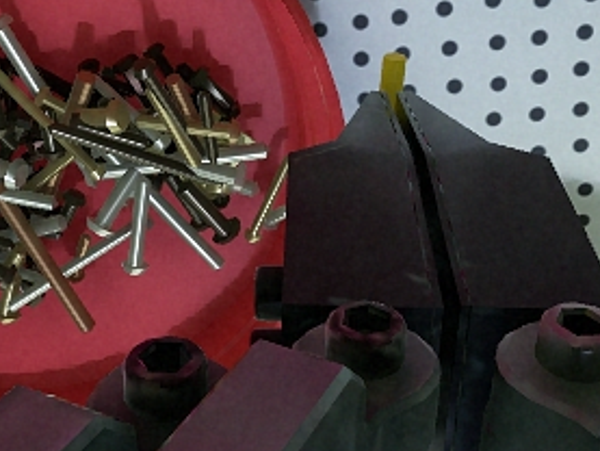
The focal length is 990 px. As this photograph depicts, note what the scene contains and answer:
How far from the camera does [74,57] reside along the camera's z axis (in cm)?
16.8

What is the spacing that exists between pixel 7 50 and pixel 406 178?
9.1 centimetres

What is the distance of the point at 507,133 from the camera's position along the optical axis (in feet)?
0.581

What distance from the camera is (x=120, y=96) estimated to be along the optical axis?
16.1 centimetres

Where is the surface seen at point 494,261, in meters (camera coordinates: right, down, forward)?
(0.015, 0.003, 0.079)

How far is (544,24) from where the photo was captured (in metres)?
0.167

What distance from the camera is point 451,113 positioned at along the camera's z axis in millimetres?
175

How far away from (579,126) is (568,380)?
120 millimetres

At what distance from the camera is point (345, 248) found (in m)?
0.081

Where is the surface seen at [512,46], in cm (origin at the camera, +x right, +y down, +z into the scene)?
(3.6, -3.0, 16.9)

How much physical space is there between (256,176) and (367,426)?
12.2 centimetres

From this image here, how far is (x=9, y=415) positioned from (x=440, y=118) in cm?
7.2

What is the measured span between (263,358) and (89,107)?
0.391 feet

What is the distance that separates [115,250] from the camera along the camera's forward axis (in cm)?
18.7

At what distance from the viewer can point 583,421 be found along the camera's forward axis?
0.061 meters

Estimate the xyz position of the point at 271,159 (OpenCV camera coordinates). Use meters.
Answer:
(-0.005, -0.012, 0.178)

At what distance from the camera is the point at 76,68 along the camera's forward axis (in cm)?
16.9

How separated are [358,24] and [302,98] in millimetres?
18
